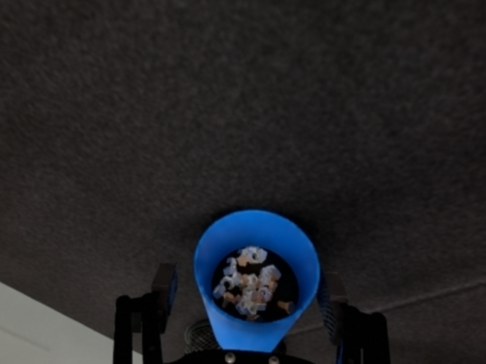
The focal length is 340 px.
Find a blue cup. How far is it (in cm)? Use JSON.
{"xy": [268, 234], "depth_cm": 19.6}
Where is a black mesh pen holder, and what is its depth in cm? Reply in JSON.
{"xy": [205, 324], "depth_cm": 27.6}
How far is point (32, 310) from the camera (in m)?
0.533
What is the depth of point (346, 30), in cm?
12.2
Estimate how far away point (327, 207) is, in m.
0.179
